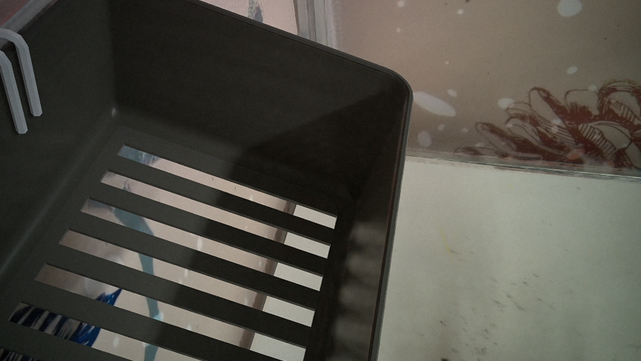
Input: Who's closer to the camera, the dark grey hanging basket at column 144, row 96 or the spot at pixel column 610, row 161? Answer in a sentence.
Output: Out of the dark grey hanging basket at column 144, row 96 and the spot at pixel column 610, row 161, closest to the camera is the dark grey hanging basket at column 144, row 96.
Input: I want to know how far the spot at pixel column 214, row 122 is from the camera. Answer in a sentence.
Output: The camera is separated from the spot at pixel column 214, row 122 by 221 mm.
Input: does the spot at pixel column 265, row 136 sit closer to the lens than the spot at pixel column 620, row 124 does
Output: yep
